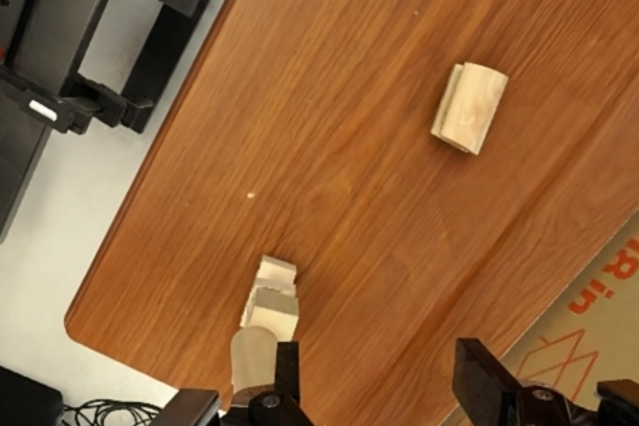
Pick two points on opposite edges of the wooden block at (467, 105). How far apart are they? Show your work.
Real size ≈ 3.8 cm
Opposite edges: (443, 96), (493, 116)
Size in the image = √((493 - 443)² + (116 - 96)²) = 54 px
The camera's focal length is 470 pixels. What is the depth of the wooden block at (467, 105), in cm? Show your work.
Depth = focal length × real size / size in the image = 470 × 3.8 / 54 = 33.1 cm
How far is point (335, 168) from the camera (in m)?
0.347
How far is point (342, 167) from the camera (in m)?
0.346
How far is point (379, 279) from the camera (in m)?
0.384
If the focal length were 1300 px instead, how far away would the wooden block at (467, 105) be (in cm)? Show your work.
Depth = focal length × real size / size in the image = 1300 × 3.8 / 54 = 91.5 cm
